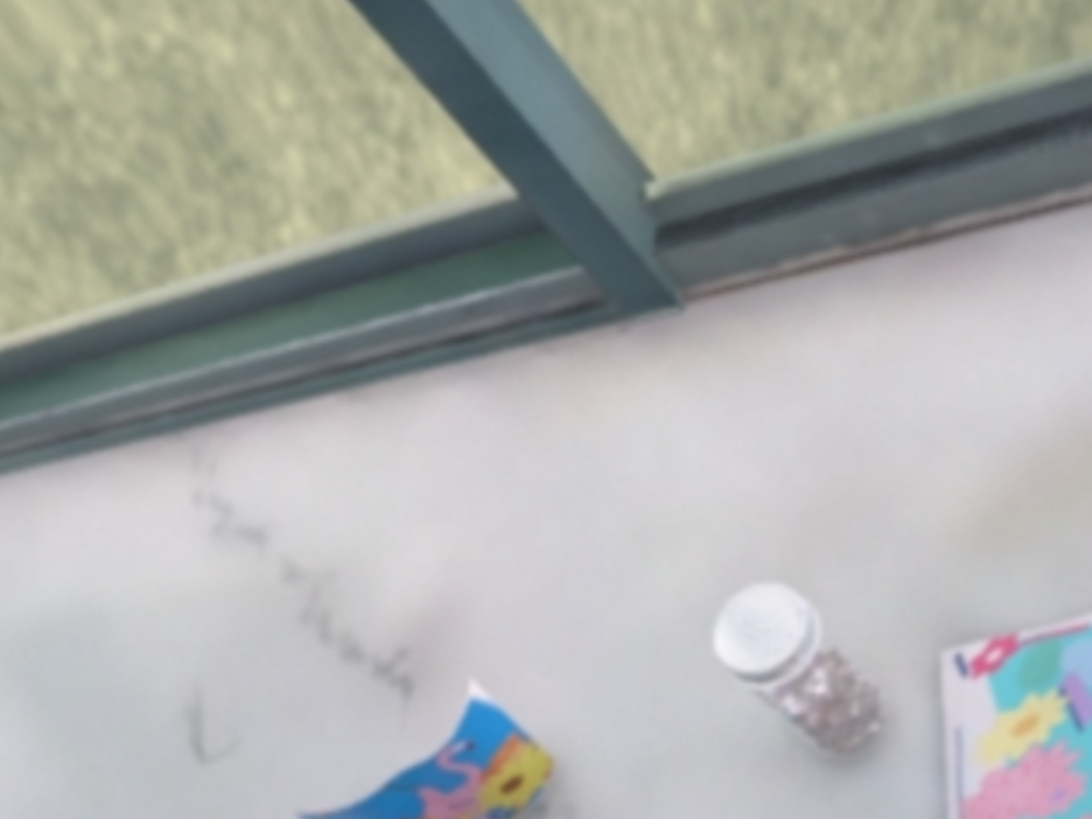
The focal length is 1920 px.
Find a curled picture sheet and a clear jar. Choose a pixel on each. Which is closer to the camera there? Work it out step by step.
Curled picture sheet: at (477, 782), depth ≈ 116.3 cm
Clear jar: at (820, 712), depth ≈ 104.4 cm
Compare the depths: 104.4 < 116.3
Answer: clear jar
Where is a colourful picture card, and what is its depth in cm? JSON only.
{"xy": [1051, 698], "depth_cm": 104.2}
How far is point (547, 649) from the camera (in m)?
1.250
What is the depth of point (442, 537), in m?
1.343
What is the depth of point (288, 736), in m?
1.345
